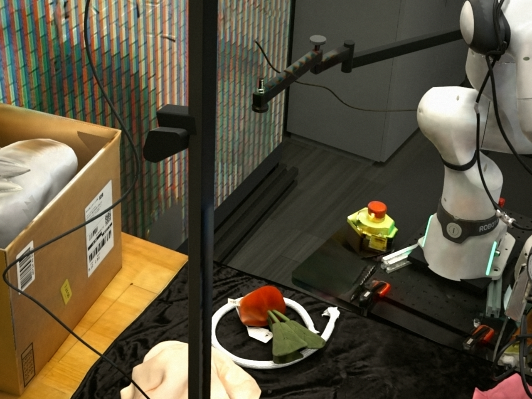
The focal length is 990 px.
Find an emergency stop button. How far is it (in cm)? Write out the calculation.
Position in the image: (381, 232)
Edge pixels: (352, 247), (393, 220)
Span in pixels = √((393 - 352)² + (247 - 220)²) = 49 px
Physical span ≈ 10.9 cm
Distance = focal length · physical span / span in pixels = 990 · 10.9 / 49 = 220.2 cm
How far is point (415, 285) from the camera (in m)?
2.034
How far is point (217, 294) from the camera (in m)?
1.903
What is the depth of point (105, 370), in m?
1.729
